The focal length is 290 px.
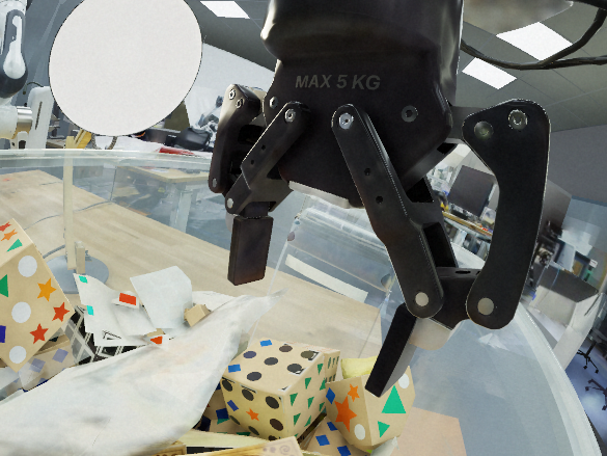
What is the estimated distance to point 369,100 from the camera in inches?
3.41

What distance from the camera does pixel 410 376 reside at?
8.35 inches

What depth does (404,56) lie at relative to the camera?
0.243 feet

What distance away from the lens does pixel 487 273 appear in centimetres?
6.4

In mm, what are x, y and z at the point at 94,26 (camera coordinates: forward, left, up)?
(203, 214, 219)

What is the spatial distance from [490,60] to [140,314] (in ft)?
1.098

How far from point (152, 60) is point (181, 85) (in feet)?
0.199

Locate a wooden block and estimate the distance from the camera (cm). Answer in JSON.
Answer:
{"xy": [18, 317], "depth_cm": 9.4}

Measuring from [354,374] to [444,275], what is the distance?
0.215m

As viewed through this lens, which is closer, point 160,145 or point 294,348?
point 294,348

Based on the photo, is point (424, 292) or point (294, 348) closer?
point (424, 292)

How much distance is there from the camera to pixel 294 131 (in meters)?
0.103

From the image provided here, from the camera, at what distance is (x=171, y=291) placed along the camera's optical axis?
0.817 ft

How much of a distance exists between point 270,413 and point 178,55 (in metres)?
0.351

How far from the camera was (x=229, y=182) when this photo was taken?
0.494 feet

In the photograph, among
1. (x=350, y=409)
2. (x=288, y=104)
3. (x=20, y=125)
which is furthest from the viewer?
(x=20, y=125)

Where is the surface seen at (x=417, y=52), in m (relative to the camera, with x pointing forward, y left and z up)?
(0.071, -0.033, 0.051)

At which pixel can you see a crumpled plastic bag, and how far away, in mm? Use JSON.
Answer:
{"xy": [164, 381], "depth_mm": 151}

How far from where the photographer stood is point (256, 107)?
13.0 centimetres
